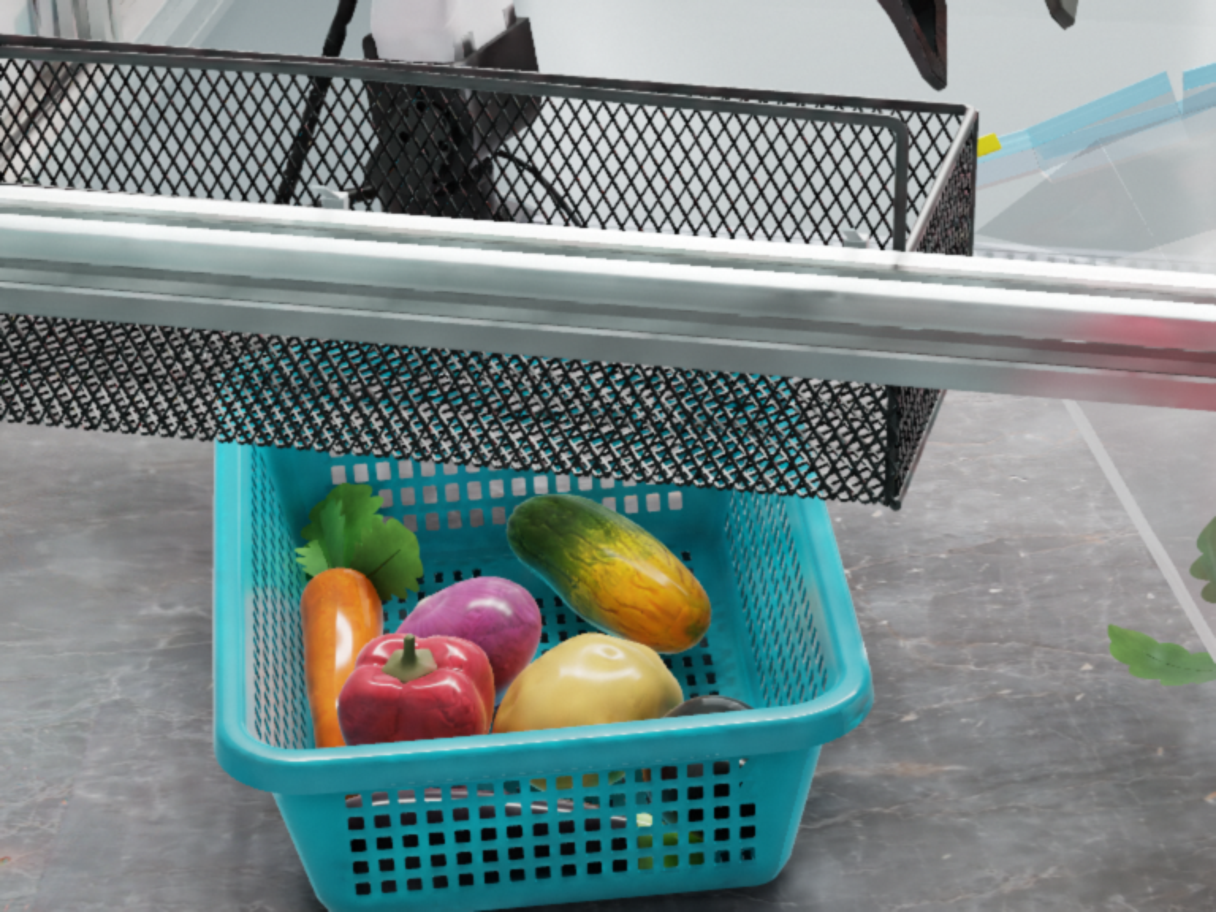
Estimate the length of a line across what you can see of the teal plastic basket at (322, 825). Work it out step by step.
True size: about 26.4 cm
Edge pixels: (214, 674), (872, 674)
Size in the image = 872 - 214 = 658 px
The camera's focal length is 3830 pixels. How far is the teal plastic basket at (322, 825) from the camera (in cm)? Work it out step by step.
Distance = focal length * true size / size in the image = 3830 * 26.4 / 658 = 153.7 cm
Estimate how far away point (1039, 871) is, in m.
1.581
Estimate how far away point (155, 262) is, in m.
1.163
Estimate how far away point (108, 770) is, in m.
1.678
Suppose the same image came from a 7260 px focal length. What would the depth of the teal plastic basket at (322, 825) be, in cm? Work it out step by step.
Distance = focal length * true size / size in the image = 7260 * 26.4 / 658 = 291.3 cm
